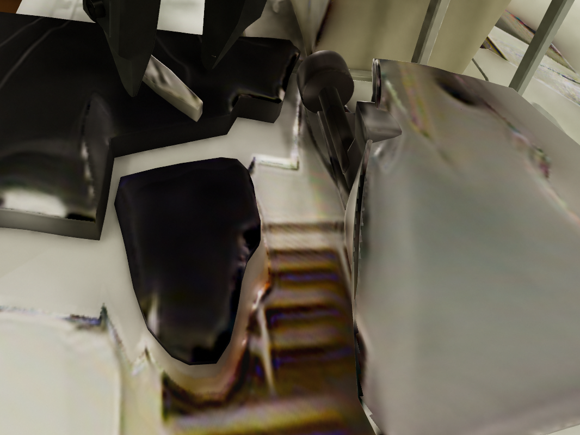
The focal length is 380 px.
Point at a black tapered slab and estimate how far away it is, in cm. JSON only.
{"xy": [173, 221], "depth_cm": 14.0}
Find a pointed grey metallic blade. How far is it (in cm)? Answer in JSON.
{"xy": [154, 69], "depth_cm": 16.8}
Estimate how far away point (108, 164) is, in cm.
14.4
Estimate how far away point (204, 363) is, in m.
0.117
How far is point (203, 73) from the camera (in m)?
0.183
